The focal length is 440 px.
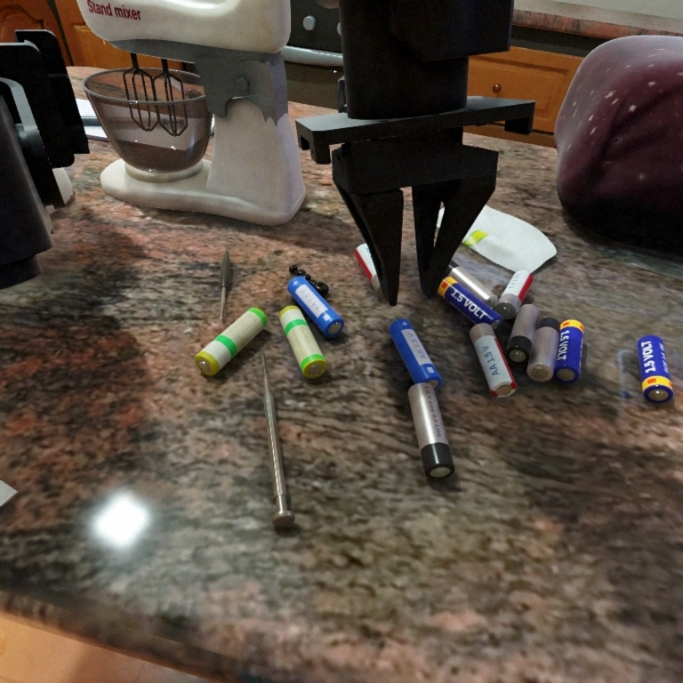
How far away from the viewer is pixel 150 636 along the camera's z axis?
15.8 centimetres

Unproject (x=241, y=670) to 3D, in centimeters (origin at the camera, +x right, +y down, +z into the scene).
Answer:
(-3.5, 11.5, 15.5)

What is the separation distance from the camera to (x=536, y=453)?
0.741 feet

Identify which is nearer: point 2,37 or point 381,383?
point 381,383

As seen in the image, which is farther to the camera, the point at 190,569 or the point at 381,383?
the point at 381,383

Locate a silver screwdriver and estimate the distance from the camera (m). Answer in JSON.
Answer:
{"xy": [277, 477], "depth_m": 0.195}

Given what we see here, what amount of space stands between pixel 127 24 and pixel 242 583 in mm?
349

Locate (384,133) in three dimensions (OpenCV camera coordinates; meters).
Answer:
(0.018, -0.088, 0.188)

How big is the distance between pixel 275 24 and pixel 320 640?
1.128 feet

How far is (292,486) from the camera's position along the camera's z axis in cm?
20.0

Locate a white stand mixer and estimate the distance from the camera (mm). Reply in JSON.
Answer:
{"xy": [239, 43], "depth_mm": 298}

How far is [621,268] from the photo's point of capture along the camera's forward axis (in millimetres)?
373

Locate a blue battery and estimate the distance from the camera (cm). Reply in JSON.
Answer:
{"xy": [419, 357], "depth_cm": 24.9}

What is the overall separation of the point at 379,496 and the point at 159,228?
27.0cm

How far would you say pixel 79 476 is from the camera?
0.19 m

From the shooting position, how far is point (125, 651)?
0.17 metres

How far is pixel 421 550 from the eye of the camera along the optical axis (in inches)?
7.25

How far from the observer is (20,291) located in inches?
10.96

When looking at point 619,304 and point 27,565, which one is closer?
point 27,565

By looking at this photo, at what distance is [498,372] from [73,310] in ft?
0.83
